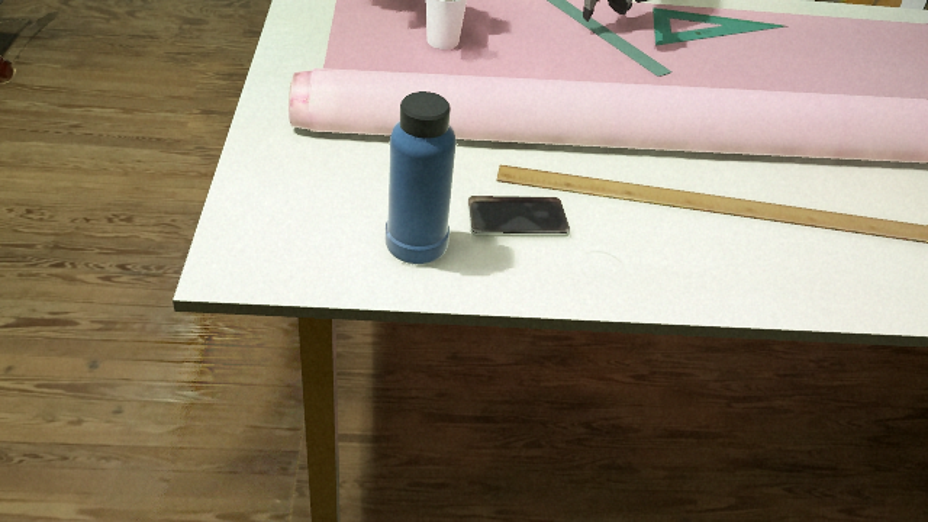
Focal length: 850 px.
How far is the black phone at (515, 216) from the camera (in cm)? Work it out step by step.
True size ≈ 15.4 cm
Edges: (468, 216), (565, 216)
Apparent size = 565 - 468 = 97 px
Distance from the camera = focal length · true size / apparent size = 850 · 15.4 / 97 = 134.9 cm
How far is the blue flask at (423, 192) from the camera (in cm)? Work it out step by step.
True size ≈ 8.6 cm
Edges: (388, 190), (450, 195)
Apparent size = √((450 - 388)² + (195 - 190)²) = 62 px
Distance from the camera = focal length · true size / apparent size = 850 · 8.6 / 62 = 117.9 cm
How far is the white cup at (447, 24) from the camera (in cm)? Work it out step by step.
True size ≈ 7.2 cm
Edges: (426, 24), (462, 24)
Apparent size = 462 - 426 = 36 px
Distance from the camera = focal length · true size / apparent size = 850 · 7.2 / 36 = 170.0 cm
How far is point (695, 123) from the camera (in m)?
1.47
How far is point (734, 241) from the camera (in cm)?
134.8
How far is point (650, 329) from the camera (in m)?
1.21
